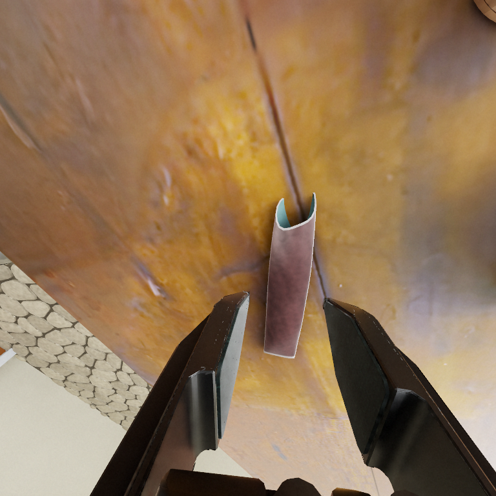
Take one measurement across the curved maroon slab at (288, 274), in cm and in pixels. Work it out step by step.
True size ~ 2.1 cm
Endpoints: (268, 272), (309, 276)
Size in pixels = sqrt((309 - 268)**2 + (276 - 272)**2) = 41 px
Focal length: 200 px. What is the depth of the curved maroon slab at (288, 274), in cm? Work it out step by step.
Depth = focal length * true size / size in pixels = 200 * 2.1 / 41 = 10.2 cm
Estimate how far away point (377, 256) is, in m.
0.100
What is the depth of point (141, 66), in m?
0.071
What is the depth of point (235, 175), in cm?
8.6
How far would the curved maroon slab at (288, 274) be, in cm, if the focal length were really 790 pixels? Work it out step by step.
Depth = focal length * true size / size in pixels = 790 * 2.1 / 41 = 40.5 cm
